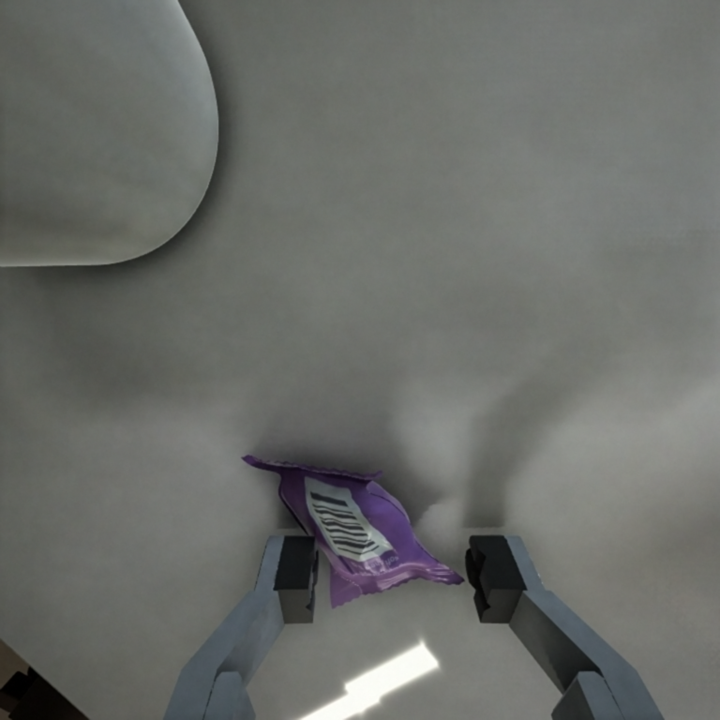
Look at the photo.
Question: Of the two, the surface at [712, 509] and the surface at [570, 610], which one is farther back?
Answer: The surface at [712, 509]

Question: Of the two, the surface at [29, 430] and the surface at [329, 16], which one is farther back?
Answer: The surface at [29, 430]

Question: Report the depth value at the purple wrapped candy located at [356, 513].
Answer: Approx. 9.1 centimetres

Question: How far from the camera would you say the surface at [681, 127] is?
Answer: Approx. 8.9 centimetres

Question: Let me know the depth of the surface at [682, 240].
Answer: Approx. 9.5 centimetres

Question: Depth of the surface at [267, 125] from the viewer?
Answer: Approx. 8.9 centimetres

